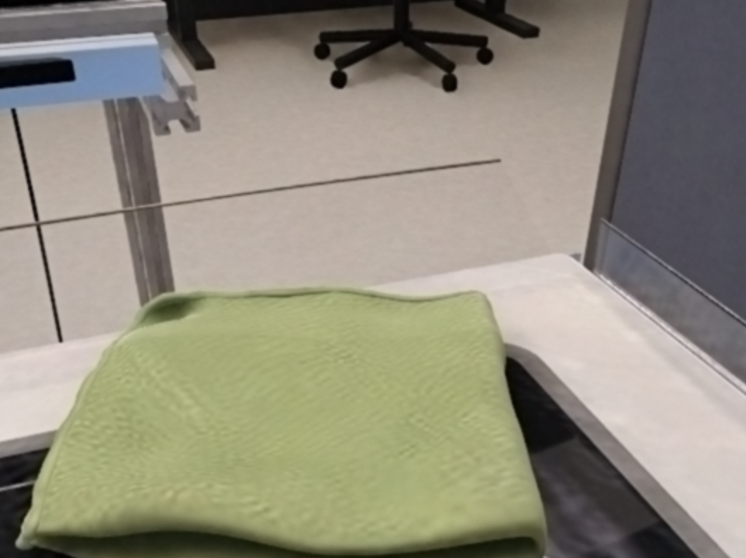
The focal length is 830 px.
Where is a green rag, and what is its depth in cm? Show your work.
Location: (409, 431)
Edge pixels: (56, 433), (521, 433)
Size in pixels = 521 - 56 = 465 px
True size: about 10.2 cm
Depth = focal length * true size / size in pixels = 830 * 10.2 / 465 = 18.2 cm
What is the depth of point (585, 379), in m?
0.23
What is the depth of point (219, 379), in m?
0.20
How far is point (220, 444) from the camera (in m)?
0.18
